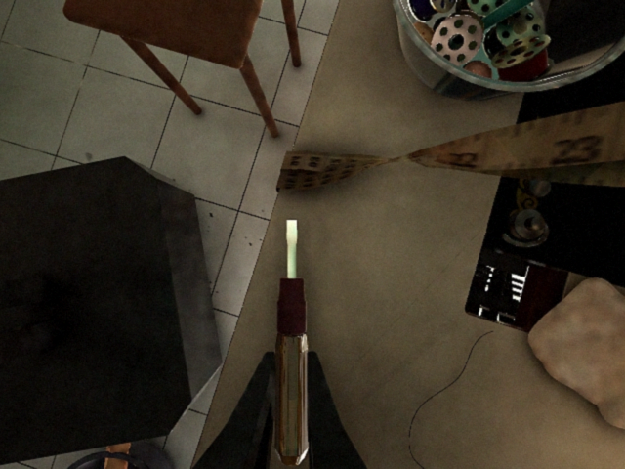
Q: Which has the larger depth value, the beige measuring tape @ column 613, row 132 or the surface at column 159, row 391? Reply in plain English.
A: The surface at column 159, row 391 is further.
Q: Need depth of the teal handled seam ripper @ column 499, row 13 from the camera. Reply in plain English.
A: Depth: 13.3 cm.
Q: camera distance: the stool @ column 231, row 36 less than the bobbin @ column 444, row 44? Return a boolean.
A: false
